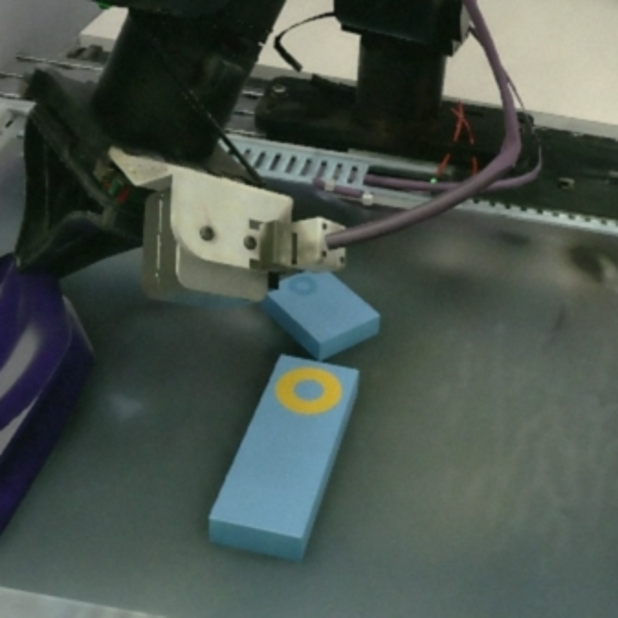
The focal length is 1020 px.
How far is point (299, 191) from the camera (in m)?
0.683
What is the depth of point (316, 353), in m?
0.549
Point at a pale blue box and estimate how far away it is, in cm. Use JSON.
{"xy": [290, 470], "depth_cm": 46.6}
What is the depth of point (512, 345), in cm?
57.9
